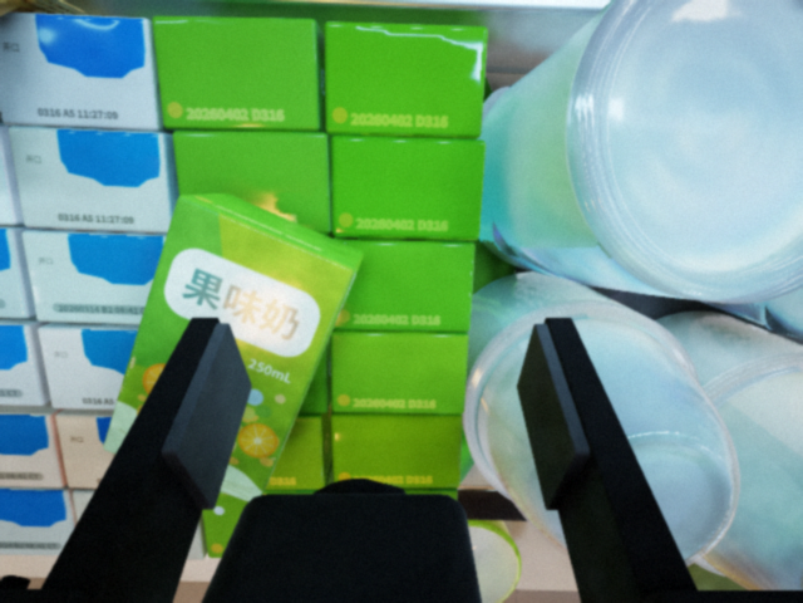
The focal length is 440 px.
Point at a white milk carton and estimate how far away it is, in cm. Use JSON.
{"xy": [69, 197], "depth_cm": 19.0}
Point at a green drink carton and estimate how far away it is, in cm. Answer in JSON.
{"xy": [420, 195], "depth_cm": 19.0}
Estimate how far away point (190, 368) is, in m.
0.101
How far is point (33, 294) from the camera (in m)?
0.201
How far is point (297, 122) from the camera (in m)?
0.183
